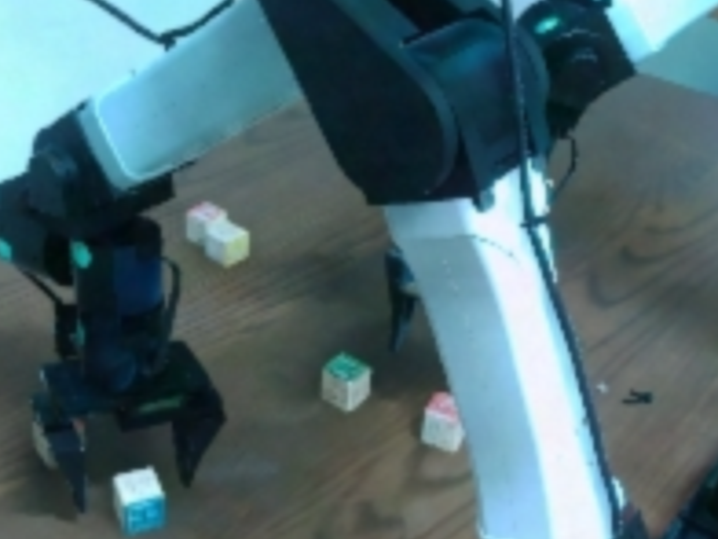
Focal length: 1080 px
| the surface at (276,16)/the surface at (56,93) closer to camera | surface at (276,16) |
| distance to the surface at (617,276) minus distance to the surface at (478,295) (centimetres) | 61.8 |
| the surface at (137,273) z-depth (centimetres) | 66.5 |
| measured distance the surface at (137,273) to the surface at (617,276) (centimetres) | 59.5 |
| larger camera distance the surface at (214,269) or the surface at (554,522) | surface at (214,269) |
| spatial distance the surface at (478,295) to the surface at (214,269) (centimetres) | 59.7 |
